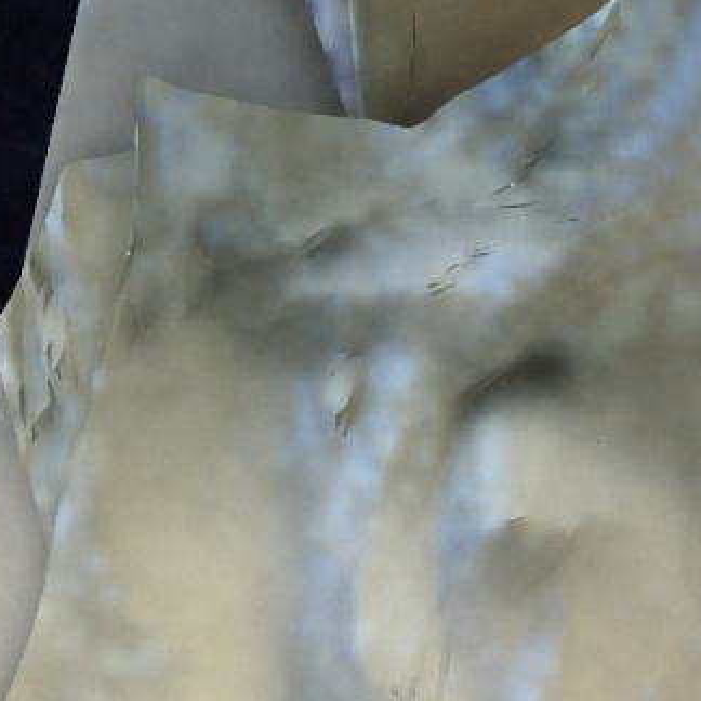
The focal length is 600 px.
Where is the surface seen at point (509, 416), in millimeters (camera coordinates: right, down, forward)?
(25, 11, 91)

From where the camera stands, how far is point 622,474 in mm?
90

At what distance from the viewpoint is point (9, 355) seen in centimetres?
13.0

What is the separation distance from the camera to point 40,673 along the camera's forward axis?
0.11 metres

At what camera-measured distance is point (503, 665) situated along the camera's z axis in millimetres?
82

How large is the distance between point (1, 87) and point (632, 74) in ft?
3.78

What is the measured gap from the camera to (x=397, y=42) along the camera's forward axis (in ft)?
0.33

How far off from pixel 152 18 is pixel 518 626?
148mm

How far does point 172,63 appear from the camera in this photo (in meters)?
0.15

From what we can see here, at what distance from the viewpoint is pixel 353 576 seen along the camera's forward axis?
3.66 inches

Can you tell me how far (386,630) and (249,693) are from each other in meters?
0.04

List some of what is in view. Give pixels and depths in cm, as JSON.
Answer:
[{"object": "crumpled sheet", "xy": [418, 606], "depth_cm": 8.9}]

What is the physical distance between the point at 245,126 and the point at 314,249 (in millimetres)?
22

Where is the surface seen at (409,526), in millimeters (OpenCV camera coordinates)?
(10, 28, 92)

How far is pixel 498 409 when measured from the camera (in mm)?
93
